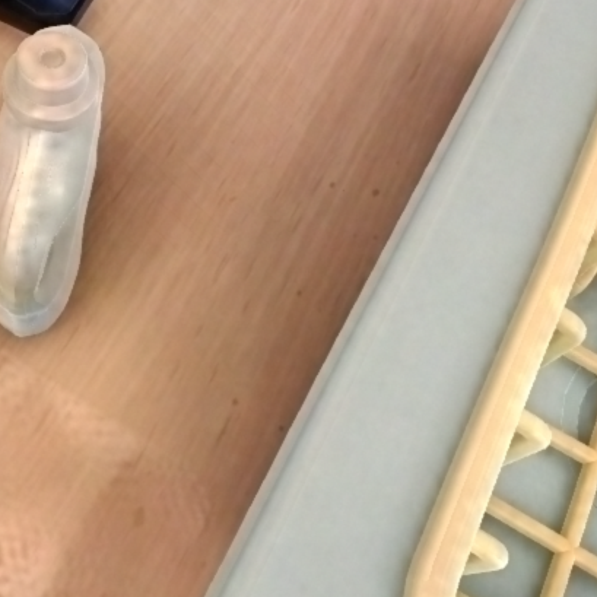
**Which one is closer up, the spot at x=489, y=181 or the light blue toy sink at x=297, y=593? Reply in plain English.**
Of the spot at x=489, y=181 and the light blue toy sink at x=297, y=593, the shallower in depth is the light blue toy sink at x=297, y=593.

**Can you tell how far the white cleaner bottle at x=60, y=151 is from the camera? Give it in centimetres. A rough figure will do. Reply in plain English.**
The white cleaner bottle at x=60, y=151 lies at roughly 17cm from the camera.

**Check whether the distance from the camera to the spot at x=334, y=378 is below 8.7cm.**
Nope

